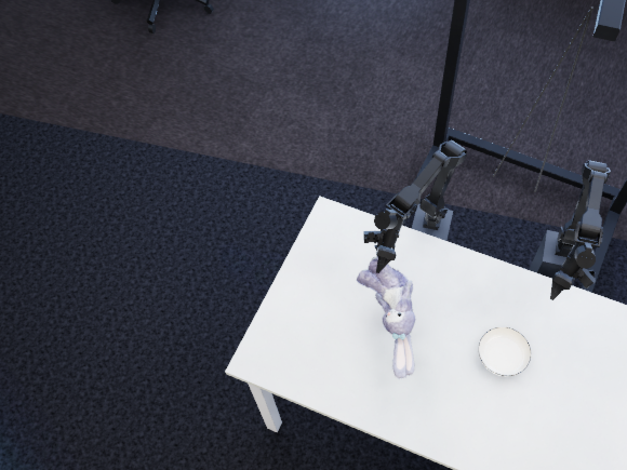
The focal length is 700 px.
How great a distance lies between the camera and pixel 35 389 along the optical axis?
3185mm

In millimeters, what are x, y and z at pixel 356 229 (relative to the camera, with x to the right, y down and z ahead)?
(162, -20, 2647)

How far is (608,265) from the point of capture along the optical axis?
10.939ft

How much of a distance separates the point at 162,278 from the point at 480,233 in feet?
5.212

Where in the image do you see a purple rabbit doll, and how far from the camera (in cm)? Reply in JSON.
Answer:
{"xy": [389, 284], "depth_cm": 233.6}

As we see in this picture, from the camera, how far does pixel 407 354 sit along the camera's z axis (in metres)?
2.277

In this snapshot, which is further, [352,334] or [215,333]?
[215,333]

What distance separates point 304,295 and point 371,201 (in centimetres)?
120.0

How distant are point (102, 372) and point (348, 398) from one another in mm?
1405

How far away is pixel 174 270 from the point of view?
11.346 feet

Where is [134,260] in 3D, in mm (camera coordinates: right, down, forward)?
(-883, 130, 3499)

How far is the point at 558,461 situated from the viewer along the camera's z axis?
2159 millimetres

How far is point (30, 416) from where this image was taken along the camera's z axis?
312.1cm

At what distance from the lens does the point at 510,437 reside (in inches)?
86.99

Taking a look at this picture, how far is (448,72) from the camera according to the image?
3.145 meters

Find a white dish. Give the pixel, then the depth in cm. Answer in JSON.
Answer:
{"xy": [493, 348], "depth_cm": 236.2}

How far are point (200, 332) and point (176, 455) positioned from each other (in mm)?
573

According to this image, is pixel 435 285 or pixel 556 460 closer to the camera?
pixel 556 460

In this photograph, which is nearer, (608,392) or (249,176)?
(608,392)
